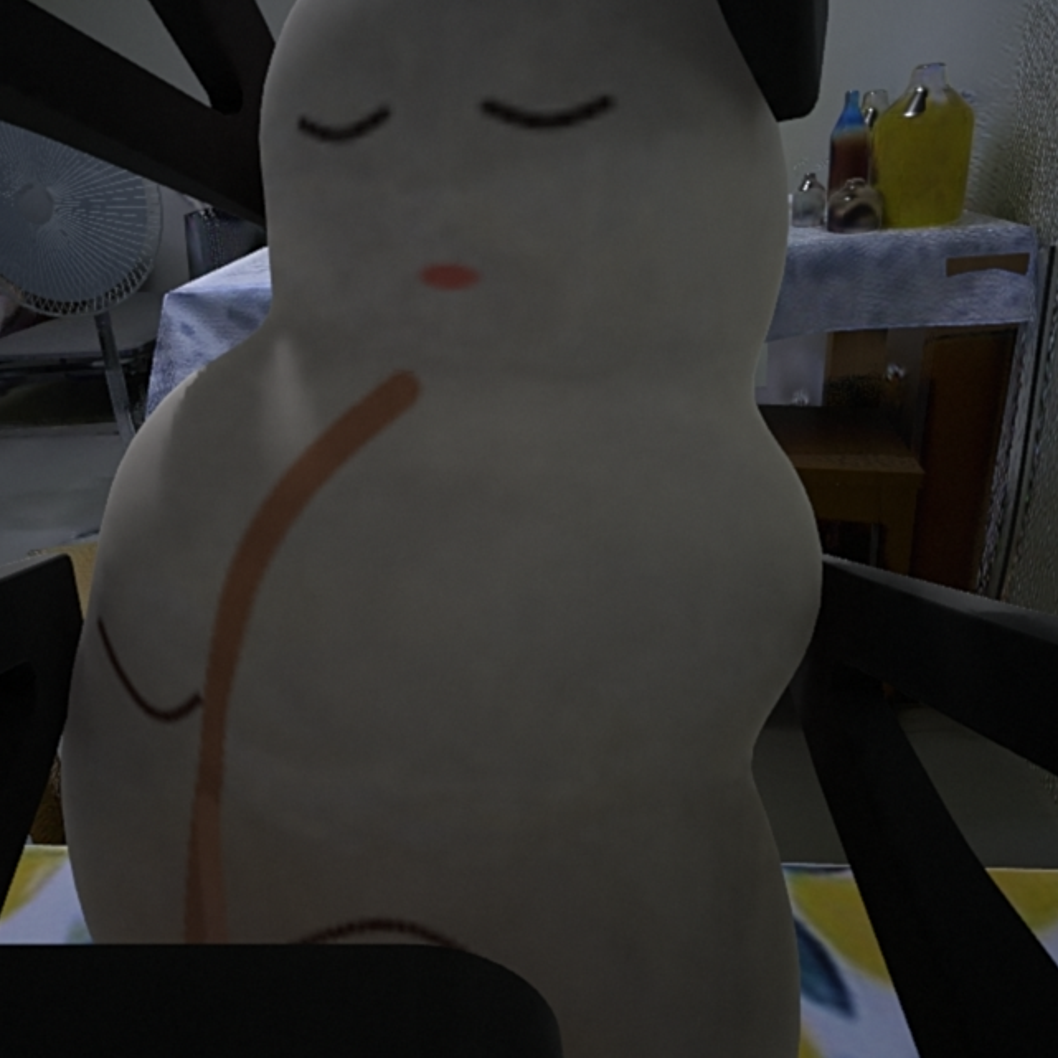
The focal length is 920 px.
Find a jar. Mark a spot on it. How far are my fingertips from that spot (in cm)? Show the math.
Where the fingertips would meet: at (432, 599), depth ≈ 11.5 cm
Jar: at (862, 200), depth ≈ 128.4 cm
Forward = object depth - fingertip depth = 128.4 - 11.5 = 116.9 cm
Right of the fingertips ≈ 60.5 cm
Down from the fingertips ≈ -39.0 cm
Distance = √(forward² + right² + down²) = √(116.9² + 60.5² + (-39.0)²) = 137.3 cm
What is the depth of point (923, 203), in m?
1.286
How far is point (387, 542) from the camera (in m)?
0.086
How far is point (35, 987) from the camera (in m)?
0.032
